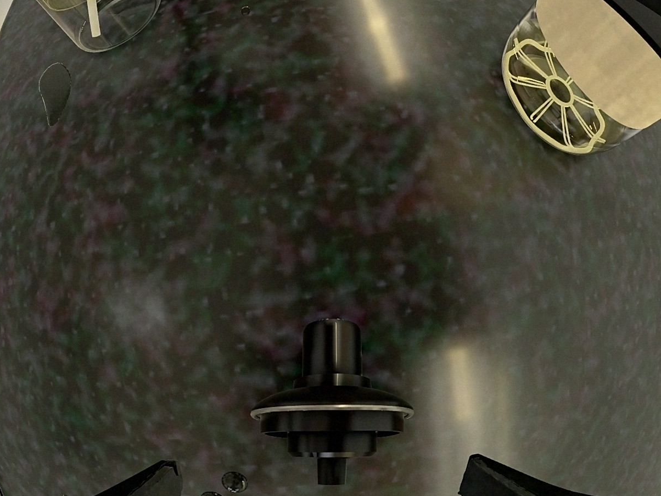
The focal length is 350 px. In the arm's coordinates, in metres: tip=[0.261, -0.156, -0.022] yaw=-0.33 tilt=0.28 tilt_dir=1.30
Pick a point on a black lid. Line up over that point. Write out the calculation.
Black lid: pixel (341, 406)
Spot straight below the gripper: (321, 458)
Gap right in the picture ≈ 0.006 m
Gap up in the picture ≈ 0.023 m
Picture right, in the arm's axes = (cos(yaw), sin(yaw)) = (cos(-0.33), sin(-0.33)) = (0.946, -0.324)
Picture up, in the arm's axes = (-sin(yaw), cos(yaw)) = (0.324, 0.946)
Move = gap right × picture right + gap up × picture up = 0.006 × (0.946, -0.324) + 0.023 × (0.324, 0.946) = (0.013, 0.020) m
Target = tip + move = (0.261, -0.156) + (0.013, 0.020) = (0.274, -0.136) m
Distance to move = √(0.013² + 0.020²) = 0.024 m
Lined up before moving (within 0.02 m)? 0.024 ≥ 0.02, so no
